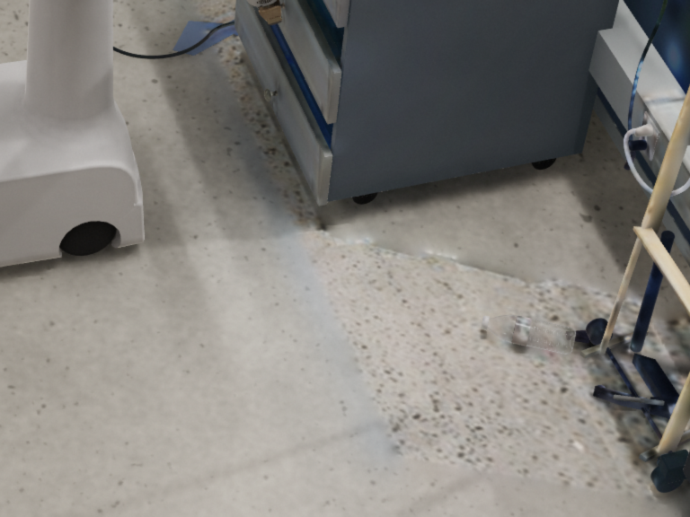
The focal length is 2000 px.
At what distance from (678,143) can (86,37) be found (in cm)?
115.7

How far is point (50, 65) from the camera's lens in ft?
12.916

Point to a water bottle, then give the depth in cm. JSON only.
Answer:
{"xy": [515, 330], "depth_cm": 412.3}

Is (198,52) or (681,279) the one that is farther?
(198,52)

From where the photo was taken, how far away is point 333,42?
407.6 centimetres

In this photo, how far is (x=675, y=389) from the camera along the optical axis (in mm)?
4077

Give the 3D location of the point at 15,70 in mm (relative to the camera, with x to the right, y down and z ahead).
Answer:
(-688, -393, 4188)

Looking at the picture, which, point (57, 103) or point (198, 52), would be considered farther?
point (198, 52)

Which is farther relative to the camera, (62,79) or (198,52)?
(198,52)

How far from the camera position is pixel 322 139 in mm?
4198

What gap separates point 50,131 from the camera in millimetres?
4041

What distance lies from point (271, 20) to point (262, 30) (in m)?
0.257

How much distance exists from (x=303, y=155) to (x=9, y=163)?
0.661 m

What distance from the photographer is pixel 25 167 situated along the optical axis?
3.993 metres

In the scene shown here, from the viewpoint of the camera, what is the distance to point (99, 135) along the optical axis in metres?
4.064

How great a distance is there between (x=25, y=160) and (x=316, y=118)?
0.640m

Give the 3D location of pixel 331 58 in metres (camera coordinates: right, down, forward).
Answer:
(-0.026, -0.402, 4.026)

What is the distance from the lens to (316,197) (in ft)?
14.035

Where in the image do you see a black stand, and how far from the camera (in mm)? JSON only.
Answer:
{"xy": [664, 394], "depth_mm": 4066}
